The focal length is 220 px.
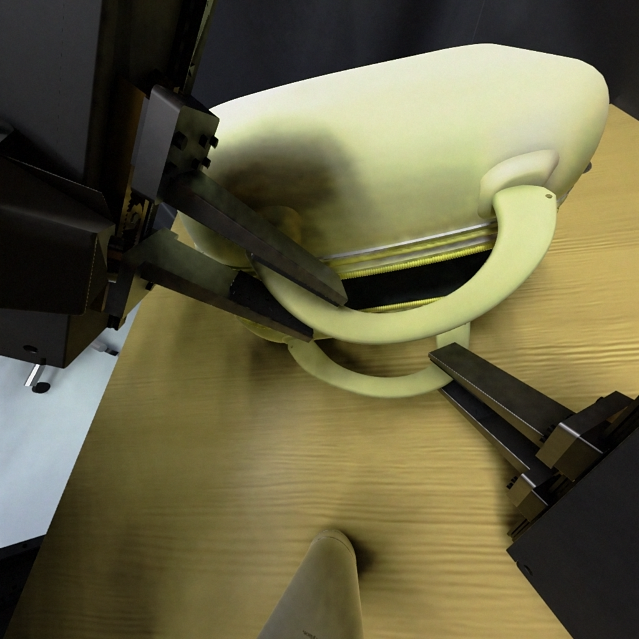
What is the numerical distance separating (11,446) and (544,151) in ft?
6.317

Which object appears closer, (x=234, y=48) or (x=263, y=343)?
(x=263, y=343)

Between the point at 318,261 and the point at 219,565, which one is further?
the point at 219,565

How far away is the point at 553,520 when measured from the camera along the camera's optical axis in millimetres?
102

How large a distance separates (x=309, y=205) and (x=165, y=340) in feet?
0.894

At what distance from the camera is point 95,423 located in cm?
24.8

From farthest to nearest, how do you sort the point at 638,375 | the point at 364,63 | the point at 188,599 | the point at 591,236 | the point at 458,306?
the point at 364,63 > the point at 591,236 > the point at 638,375 > the point at 188,599 > the point at 458,306

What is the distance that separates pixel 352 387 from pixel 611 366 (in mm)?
253

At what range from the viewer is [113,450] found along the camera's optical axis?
9.11 inches

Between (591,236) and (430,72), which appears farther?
(591,236)

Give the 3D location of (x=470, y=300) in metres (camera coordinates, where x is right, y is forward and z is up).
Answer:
(0.065, 0.096, 0.008)

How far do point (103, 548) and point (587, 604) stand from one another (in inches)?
12.99

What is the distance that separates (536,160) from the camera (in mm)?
109

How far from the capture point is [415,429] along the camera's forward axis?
0.204m

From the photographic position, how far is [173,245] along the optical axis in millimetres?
96

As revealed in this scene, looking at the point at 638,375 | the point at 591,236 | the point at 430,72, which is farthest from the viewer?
the point at 591,236

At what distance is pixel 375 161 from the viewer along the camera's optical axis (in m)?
0.110

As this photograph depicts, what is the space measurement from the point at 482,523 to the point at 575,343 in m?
0.191

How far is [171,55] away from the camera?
0.064 meters

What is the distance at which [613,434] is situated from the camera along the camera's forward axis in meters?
0.080

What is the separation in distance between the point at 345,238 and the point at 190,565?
0.919ft

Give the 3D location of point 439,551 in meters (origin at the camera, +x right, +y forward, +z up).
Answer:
(0.089, 0.165, -0.173)

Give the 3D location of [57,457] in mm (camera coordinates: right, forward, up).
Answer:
(-1159, 982, -612)
